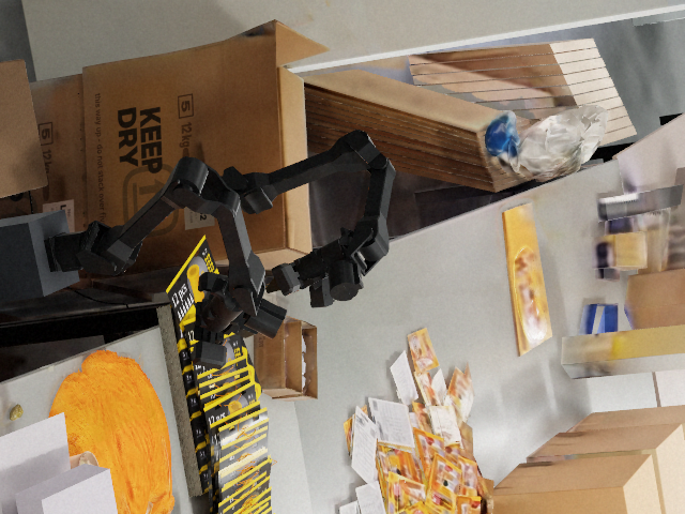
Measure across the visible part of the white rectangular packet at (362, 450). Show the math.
Real size ~ 16.1 cm
Opposite edges: (361, 476), (364, 413)
Size in the image = sqrt((364 - 361)**2 + (476 - 413)**2) = 63 px
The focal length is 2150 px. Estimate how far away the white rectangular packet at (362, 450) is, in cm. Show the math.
Depth = focal length * real size / size in the image = 2150 * 16.1 / 63 = 549.4 cm
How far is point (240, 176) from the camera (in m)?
4.533
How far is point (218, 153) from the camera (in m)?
4.815
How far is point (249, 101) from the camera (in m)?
4.800
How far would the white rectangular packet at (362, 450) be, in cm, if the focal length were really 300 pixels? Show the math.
Depth = focal length * real size / size in the image = 300 * 16.1 / 63 = 76.7 cm
